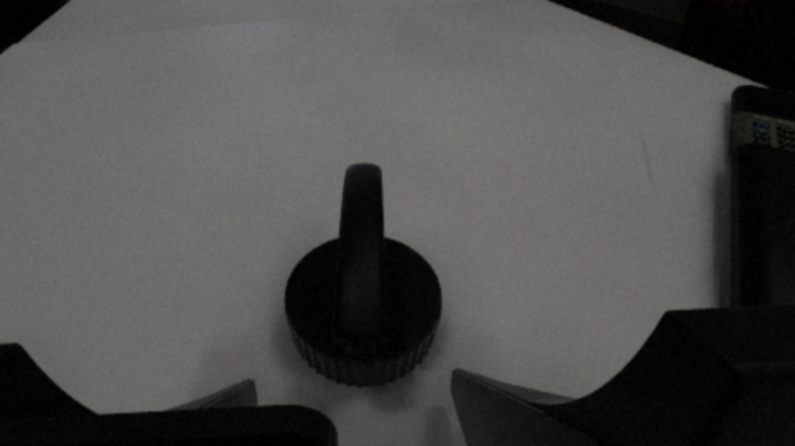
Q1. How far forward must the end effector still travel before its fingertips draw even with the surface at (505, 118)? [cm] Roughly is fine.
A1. About 23 centimetres, forward only.

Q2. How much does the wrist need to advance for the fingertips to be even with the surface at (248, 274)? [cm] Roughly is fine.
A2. 7 centimetres more.

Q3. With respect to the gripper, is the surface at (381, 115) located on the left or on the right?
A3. Right, as far as I can tell.

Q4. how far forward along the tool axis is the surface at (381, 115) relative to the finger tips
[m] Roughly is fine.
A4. 0.24 metres along the approach axis.

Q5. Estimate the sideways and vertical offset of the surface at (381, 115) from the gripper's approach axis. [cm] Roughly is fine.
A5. To center the surface at (381, 115) on the tool axis, the gripper moves 3 centimetres to the right and 4 centimetres up.

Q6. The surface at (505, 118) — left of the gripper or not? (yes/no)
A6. No

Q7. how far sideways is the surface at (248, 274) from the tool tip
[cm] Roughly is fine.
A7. Just about 5 centimetres to the left.

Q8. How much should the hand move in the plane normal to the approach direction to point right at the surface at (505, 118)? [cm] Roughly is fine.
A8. It's 13 centimetres to the right and 4 centimetres up in the gripper's frame.

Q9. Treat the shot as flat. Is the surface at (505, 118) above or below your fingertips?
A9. In the shot, the surface at (505, 118) is above the fingertips.

